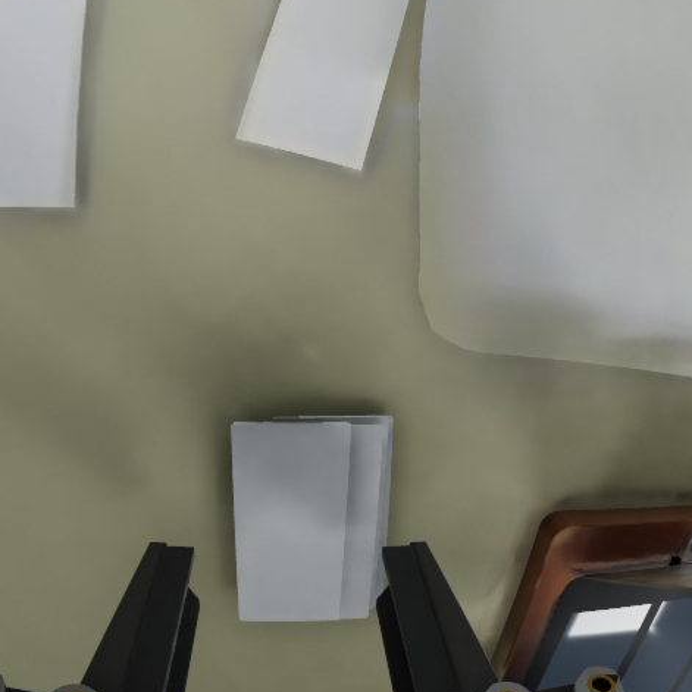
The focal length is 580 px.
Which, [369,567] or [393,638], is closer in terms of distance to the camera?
[393,638]

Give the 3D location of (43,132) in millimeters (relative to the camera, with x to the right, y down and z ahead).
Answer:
(-84, -62, 139)

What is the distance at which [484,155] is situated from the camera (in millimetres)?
154

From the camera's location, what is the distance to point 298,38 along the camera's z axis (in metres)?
0.142

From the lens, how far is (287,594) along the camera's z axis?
0.579 ft

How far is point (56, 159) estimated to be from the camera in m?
0.142

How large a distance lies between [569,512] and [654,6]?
17.3 centimetres

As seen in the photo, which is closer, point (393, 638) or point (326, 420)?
point (393, 638)

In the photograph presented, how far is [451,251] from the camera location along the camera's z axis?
162 millimetres

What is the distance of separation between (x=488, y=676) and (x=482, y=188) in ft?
0.407

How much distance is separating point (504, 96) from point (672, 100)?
0.058 meters

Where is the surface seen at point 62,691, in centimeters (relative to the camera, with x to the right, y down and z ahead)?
(-5.0, 6.3, 8.2)

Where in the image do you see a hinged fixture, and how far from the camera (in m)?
[578,554], 0.186 m

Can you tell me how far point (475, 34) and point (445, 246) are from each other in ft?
0.205

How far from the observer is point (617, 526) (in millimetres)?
185

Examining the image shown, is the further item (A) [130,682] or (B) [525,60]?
(B) [525,60]

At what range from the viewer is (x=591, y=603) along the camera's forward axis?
19.4cm

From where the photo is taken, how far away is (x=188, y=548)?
5.48 inches
